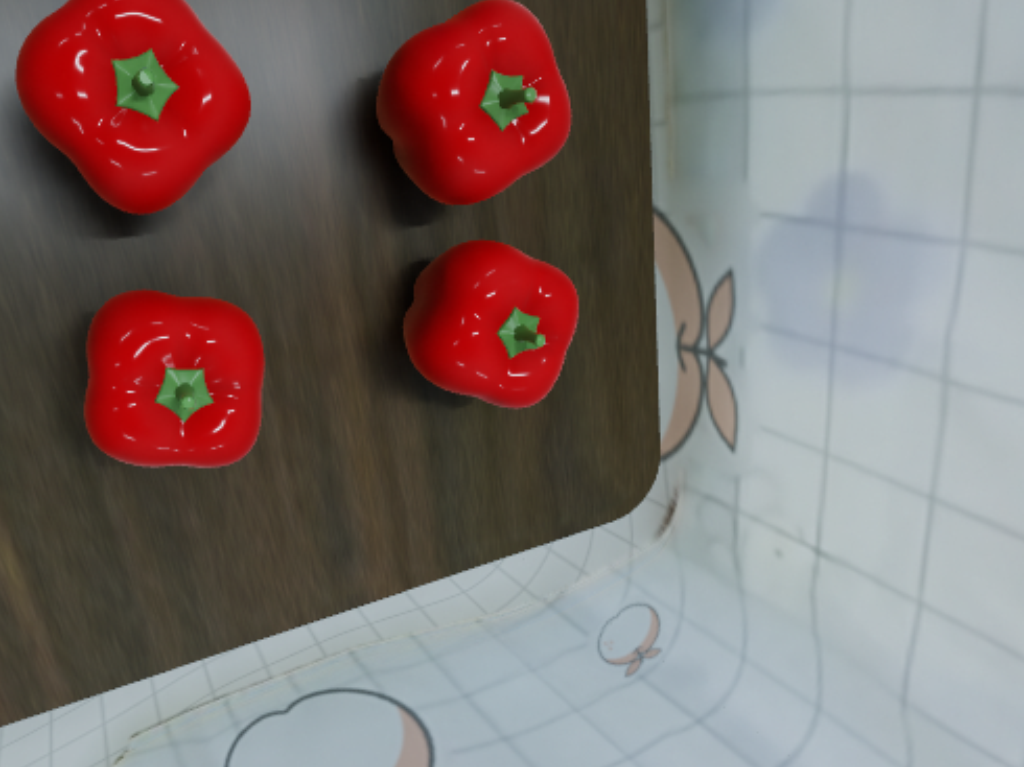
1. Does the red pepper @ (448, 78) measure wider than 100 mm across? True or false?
False
